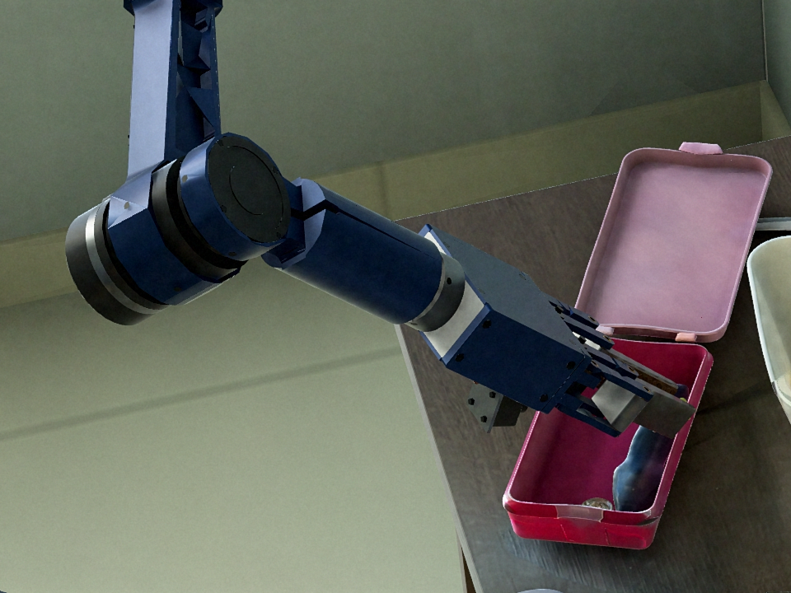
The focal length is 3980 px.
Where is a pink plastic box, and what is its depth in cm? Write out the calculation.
Pixel: (636, 272)
Edges: (602, 222), (744, 263)
Span in pixels = √((744 − 602)² + (263 − 222)²) = 148 px
Actual span ≈ 9.2 cm
Distance from the camera = focal length × actual span / span in pixels = 3980 × 9.2 / 148 = 247.4 cm
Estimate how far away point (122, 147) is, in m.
3.587
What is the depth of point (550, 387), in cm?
209.9
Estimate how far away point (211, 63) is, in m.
2.059
